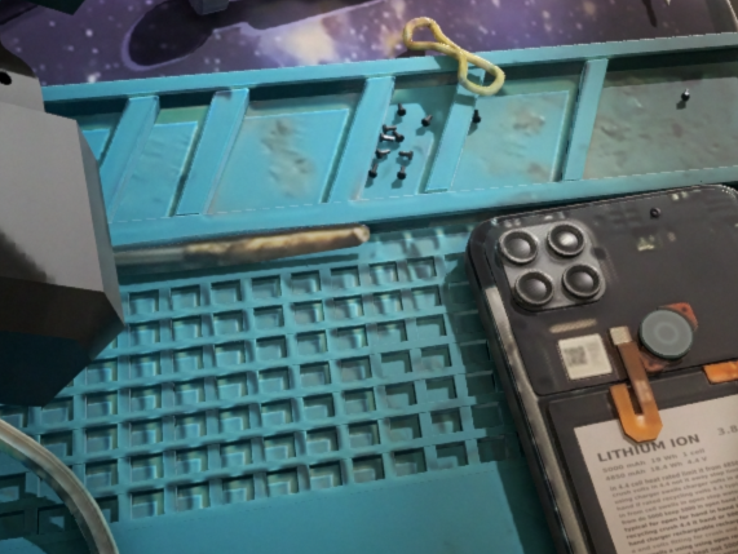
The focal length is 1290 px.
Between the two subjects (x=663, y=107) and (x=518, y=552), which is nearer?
(x=518, y=552)

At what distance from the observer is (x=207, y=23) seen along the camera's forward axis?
0.35m

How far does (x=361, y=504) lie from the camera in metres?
0.27

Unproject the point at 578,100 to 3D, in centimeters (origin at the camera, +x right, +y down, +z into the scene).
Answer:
(5.5, -4.6, 33.2)

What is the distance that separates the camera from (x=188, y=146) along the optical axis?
32.2cm

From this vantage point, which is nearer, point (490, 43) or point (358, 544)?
point (358, 544)

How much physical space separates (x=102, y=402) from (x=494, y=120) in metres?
0.12

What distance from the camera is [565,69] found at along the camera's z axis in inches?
13.42

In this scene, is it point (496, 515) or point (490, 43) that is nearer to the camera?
point (496, 515)

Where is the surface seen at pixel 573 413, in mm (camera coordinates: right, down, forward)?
(44, 30, 278)

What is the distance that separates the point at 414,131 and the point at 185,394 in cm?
9.2

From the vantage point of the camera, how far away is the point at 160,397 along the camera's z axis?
285 millimetres

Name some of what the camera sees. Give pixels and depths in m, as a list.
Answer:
- open black phone [663,416]: 0.279 m
- yellow rubber band [443,44]: 0.335 m

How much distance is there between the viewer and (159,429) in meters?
0.28

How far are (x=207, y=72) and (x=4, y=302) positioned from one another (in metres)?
0.16

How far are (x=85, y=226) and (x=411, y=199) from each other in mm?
119

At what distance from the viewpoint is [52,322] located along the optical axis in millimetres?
197

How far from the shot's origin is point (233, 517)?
270 mm
